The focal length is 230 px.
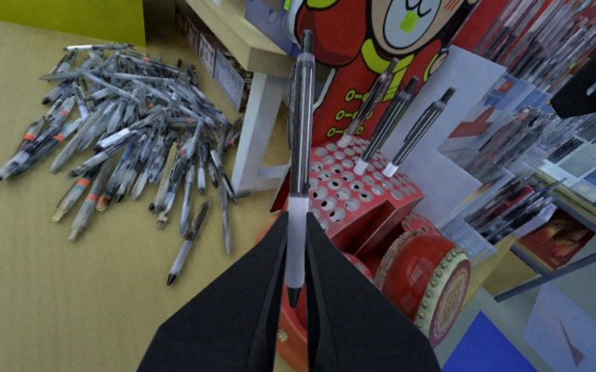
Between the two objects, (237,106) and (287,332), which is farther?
(237,106)

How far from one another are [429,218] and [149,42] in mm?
912

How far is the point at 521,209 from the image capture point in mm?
399

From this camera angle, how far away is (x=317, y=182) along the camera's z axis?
0.243 meters

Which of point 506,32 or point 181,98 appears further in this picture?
point 181,98

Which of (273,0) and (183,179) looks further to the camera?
(183,179)

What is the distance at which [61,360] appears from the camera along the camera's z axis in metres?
0.197

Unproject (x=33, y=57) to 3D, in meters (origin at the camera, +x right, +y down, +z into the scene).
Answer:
(-0.544, -0.266, 0.471)

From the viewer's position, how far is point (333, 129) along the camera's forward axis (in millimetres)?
271

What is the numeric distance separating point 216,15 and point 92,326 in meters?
0.337

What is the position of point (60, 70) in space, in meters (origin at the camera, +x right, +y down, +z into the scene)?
(-0.454, -0.222, 0.438)

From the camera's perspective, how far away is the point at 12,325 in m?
0.201

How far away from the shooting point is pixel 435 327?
0.211m

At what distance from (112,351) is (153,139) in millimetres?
299

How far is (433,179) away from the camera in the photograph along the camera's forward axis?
0.361 m

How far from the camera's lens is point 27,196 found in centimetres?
27.9

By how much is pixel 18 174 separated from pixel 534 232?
6.840 ft
